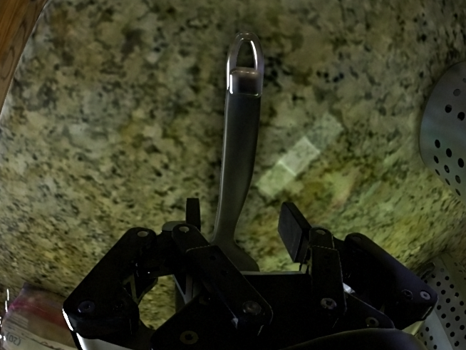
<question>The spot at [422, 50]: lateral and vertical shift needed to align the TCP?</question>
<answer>15.0 centimetres to the right, 12.6 centimetres up</answer>
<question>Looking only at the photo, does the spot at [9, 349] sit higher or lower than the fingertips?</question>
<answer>lower</answer>
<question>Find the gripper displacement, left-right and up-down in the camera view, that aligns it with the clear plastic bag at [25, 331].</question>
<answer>24.9 centimetres to the left, 19.2 centimetres down</answer>
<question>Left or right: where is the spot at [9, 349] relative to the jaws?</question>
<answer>left</answer>
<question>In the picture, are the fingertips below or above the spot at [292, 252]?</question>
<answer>above</answer>
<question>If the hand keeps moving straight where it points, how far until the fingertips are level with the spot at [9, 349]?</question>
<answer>1.9 centimetres</answer>
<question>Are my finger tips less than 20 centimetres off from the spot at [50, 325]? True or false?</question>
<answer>false</answer>
